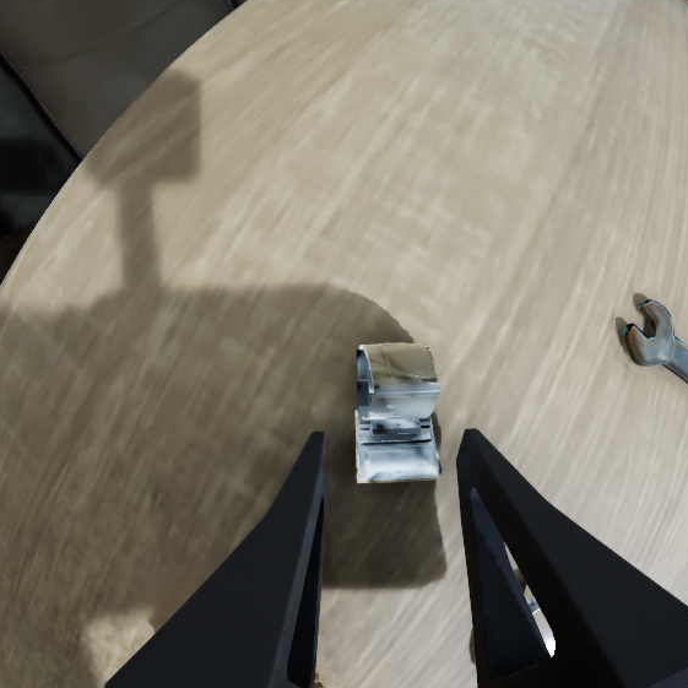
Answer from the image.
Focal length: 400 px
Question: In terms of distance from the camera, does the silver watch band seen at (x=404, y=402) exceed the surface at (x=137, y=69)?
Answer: nope

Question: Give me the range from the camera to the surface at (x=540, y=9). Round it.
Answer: 6 in

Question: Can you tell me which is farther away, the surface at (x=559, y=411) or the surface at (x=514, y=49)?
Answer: the surface at (x=514, y=49)

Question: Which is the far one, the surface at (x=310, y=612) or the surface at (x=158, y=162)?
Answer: the surface at (x=158, y=162)

